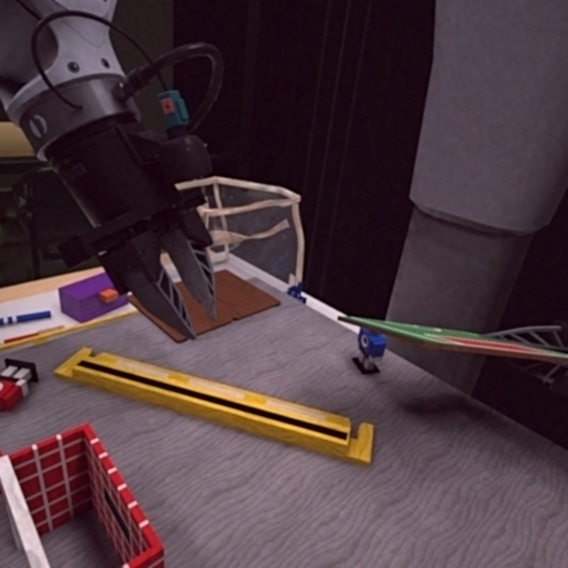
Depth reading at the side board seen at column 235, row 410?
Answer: 0.339 metres, roughly.
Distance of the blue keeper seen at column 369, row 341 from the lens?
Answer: Roughly 0.413 metres from the viewpoint.
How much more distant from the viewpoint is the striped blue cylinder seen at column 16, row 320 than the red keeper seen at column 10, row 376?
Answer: Around 0.344 metres, I think.
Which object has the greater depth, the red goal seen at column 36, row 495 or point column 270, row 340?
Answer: Point column 270, row 340 is deeper.
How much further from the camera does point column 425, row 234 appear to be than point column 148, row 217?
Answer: Around 0.223 metres, I think.
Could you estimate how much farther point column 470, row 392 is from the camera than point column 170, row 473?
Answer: Looks like 0.313 metres.
